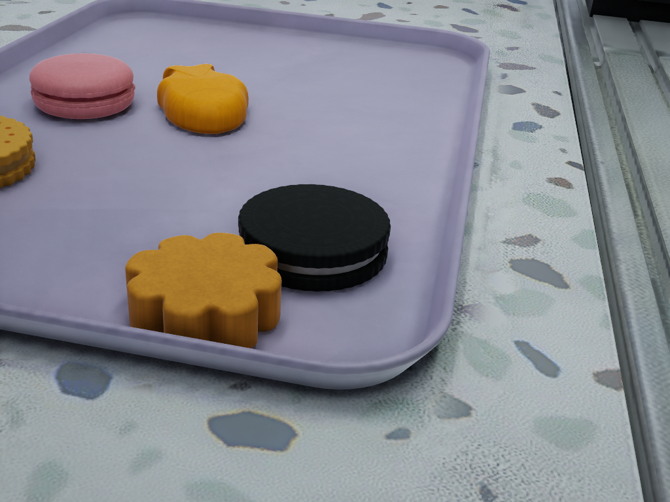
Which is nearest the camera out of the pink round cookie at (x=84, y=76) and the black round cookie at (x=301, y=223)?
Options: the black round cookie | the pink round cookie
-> the black round cookie
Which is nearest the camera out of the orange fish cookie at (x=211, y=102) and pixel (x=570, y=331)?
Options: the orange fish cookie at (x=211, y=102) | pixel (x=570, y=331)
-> pixel (x=570, y=331)
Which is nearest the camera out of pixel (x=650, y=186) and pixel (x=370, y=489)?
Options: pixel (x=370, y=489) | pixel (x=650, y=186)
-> pixel (x=370, y=489)
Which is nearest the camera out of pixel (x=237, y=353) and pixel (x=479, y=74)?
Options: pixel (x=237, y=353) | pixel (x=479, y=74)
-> pixel (x=237, y=353)
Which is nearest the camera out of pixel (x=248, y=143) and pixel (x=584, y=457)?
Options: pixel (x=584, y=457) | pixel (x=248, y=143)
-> pixel (x=584, y=457)
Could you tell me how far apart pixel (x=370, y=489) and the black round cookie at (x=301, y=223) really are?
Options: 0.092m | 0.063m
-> 0.092m
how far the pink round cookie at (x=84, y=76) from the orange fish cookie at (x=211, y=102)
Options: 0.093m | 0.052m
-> 0.052m
